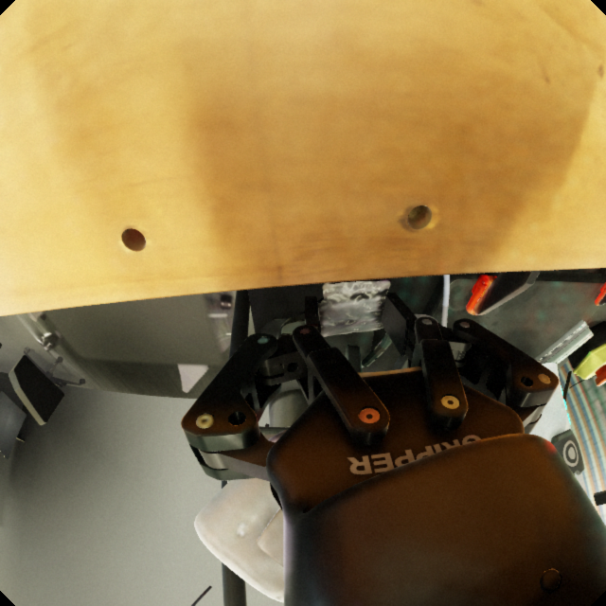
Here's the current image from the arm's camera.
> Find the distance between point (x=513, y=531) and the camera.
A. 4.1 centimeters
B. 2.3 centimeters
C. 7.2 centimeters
B
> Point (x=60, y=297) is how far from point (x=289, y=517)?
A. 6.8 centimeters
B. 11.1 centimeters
B
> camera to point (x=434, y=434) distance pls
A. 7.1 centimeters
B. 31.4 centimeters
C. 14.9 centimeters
A
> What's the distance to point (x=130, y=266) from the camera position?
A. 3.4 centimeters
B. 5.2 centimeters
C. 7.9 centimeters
C
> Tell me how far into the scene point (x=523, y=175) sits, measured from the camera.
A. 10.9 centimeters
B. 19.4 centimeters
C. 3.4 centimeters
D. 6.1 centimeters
D
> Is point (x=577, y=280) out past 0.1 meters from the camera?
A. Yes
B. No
A
